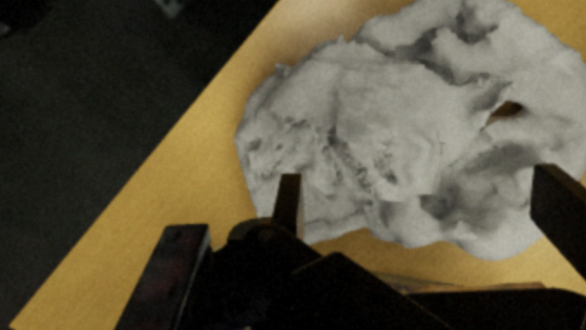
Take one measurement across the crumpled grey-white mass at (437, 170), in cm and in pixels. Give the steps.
Physical span ≈ 15.3 cm
Opposite edges: (371, 17), (474, 256)
Span in the image = √((474 − 371)² + (256 − 17)²) = 260 px
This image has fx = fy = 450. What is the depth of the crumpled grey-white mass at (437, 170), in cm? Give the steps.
Distance = focal length × physical span / span in the image = 450 × 15.3 / 260 = 26.5 cm
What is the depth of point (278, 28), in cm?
29.6
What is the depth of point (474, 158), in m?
0.302
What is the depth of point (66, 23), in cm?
102.3
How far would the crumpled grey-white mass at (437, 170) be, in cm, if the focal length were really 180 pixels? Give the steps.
Distance = focal length × physical span / span in the image = 180 × 15.3 / 260 = 10.6 cm
